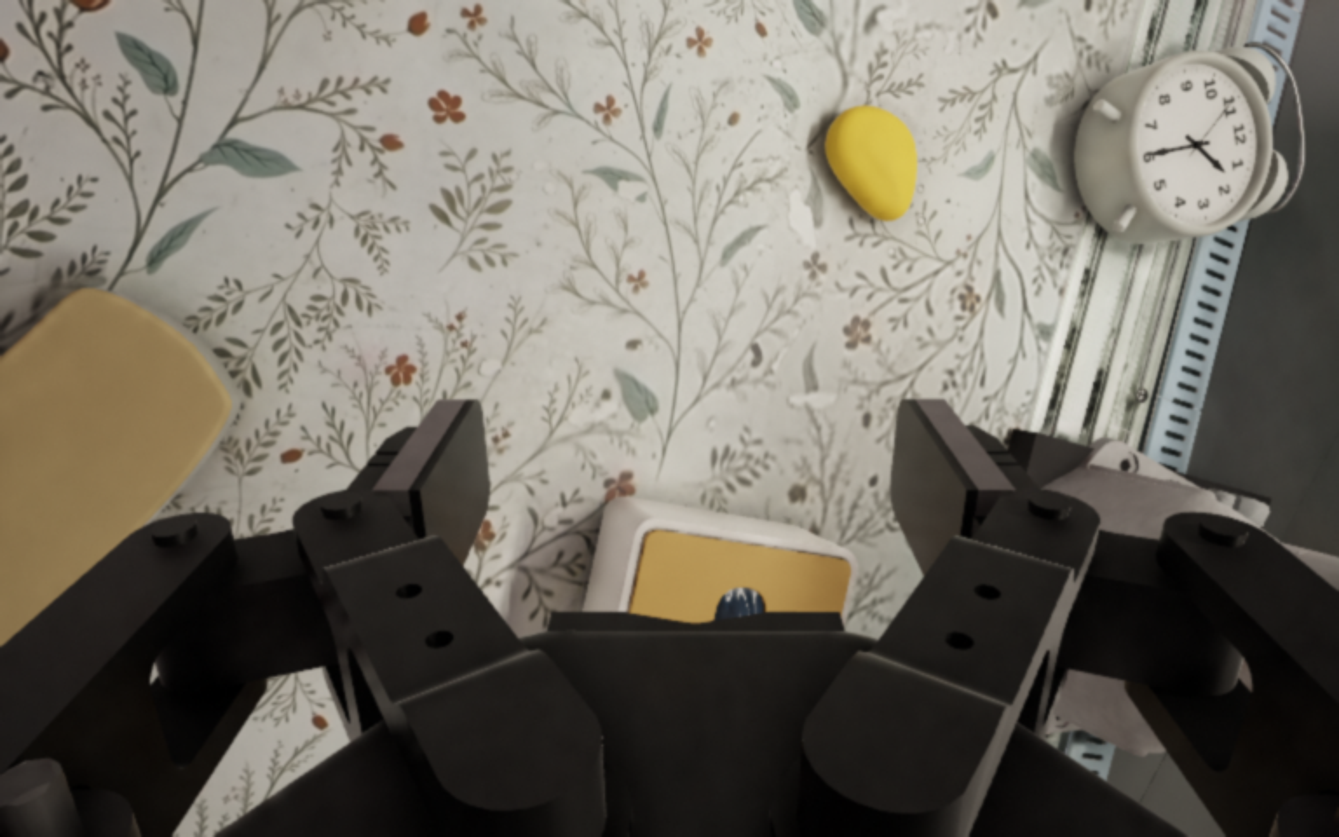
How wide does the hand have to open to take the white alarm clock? 104 millimeters
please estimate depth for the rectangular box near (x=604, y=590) 422 millimeters
